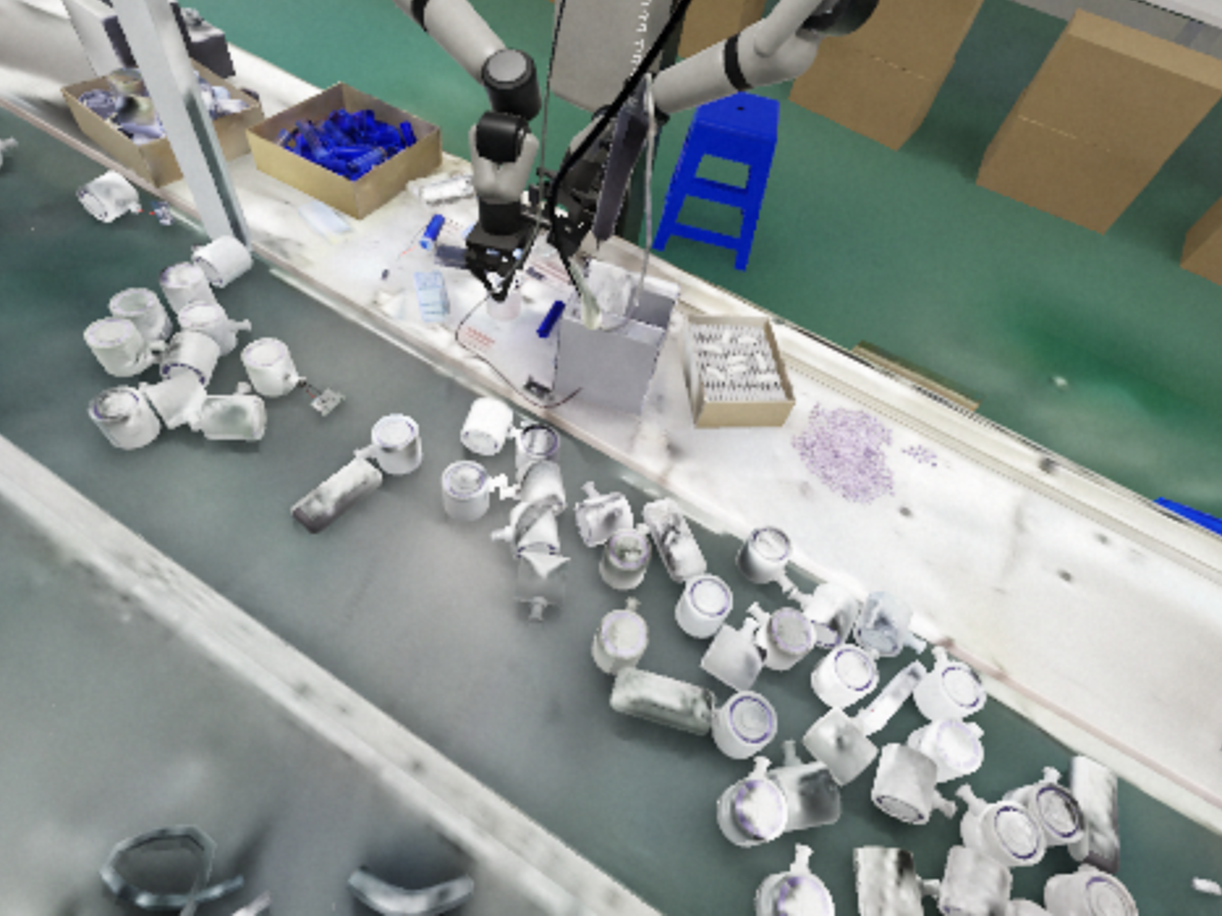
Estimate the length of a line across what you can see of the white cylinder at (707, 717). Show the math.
Real size ≈ 16.5 cm
Edges: (612, 698), (776, 731)
Size in pixels = √((776 − 612)² + (731 − 698)²) = 167 px
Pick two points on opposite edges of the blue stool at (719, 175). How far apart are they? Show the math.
Real size ≈ 28.7 cm
Edges: (676, 165), (766, 186)
Size in pixels = √((766 − 676)² + (186 − 165)²) = 92 px
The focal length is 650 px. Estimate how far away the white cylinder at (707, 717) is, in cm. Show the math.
Distance from the camera = focal length × real size ÷ size in pixels = 650 × 16.5 ÷ 167 = 64.2 cm
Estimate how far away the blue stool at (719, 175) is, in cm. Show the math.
Distance from the camera = focal length × real size ÷ size in pixels = 650 × 28.7 ÷ 92 = 202.8 cm
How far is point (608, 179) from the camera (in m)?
0.88
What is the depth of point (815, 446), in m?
0.91
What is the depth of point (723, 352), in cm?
93.5
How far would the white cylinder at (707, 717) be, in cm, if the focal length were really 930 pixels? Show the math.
Distance from the camera = focal length × real size ÷ size in pixels = 930 × 16.5 ÷ 167 = 91.9 cm
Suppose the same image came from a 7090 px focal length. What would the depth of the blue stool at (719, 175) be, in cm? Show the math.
Distance from the camera = focal length × real size ÷ size in pixels = 7090 × 28.7 ÷ 92 = 2211.8 cm
